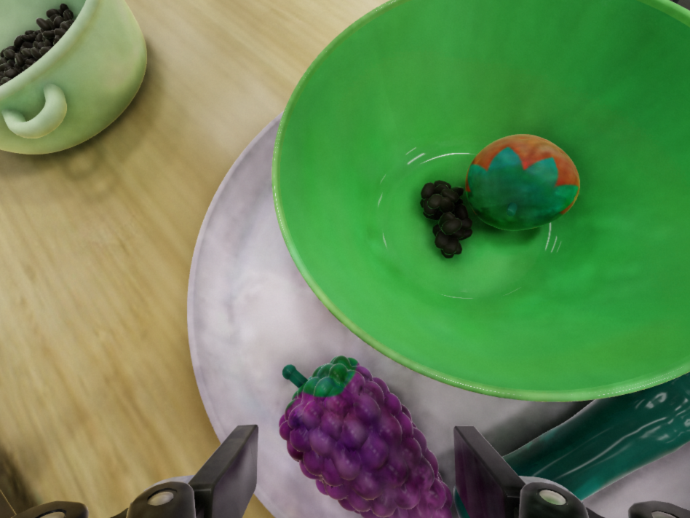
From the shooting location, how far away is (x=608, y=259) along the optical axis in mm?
125

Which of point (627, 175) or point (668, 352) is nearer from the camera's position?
point (668, 352)

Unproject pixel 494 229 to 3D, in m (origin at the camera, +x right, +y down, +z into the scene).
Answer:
(0.077, -0.015, 0.157)

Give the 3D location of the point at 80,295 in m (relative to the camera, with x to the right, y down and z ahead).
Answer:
(-0.160, 0.022, 0.193)

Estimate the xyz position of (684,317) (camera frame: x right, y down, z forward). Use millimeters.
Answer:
(97, 17, 86)

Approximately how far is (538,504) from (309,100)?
141mm

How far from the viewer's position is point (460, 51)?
143 millimetres

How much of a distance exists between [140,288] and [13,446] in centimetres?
10.1

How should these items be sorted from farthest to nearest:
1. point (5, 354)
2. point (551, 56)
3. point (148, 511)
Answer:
point (5, 354)
point (551, 56)
point (148, 511)

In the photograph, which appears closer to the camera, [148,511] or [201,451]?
[148,511]

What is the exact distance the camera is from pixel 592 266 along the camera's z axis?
0.129 metres

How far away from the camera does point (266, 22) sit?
23.7 cm

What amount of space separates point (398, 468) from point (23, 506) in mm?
195

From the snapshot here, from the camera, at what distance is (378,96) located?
0.149 metres

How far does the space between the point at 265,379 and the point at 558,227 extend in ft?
0.536

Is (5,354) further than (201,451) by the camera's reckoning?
Yes

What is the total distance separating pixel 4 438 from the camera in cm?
17.5

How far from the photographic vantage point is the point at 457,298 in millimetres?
149

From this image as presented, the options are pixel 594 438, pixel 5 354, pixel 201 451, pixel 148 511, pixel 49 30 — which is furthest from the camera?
pixel 49 30

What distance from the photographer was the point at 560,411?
5.21 inches

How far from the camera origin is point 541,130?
0.152 m

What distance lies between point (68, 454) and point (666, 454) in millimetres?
264

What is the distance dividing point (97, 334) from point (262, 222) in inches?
4.48
